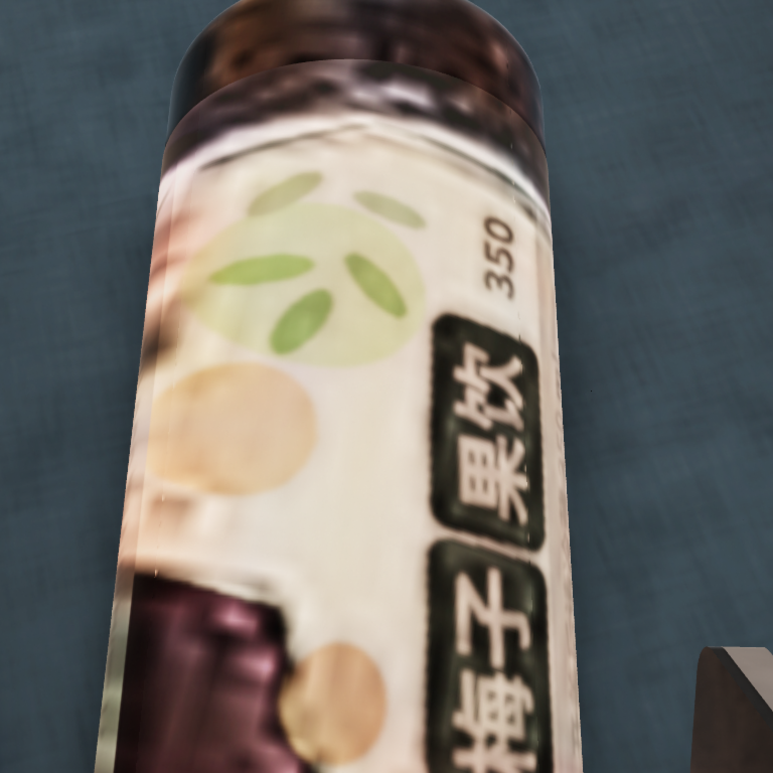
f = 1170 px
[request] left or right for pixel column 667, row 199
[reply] My answer: right.
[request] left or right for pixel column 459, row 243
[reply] My answer: right.
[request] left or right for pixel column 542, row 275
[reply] My answer: right.
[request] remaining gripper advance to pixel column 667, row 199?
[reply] Estimated 11 centimeters.
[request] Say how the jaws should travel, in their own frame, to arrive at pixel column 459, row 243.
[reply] Move 2 centimeters to the right, 6 centimeters up and 3 centimeters forward.
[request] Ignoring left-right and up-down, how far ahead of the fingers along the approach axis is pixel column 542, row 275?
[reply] It's 4 centimeters.
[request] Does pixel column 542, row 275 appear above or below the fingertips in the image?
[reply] Pixel column 542, row 275 appears above the fingertips in the image.
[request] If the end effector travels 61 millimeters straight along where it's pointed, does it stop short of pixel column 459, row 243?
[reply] No
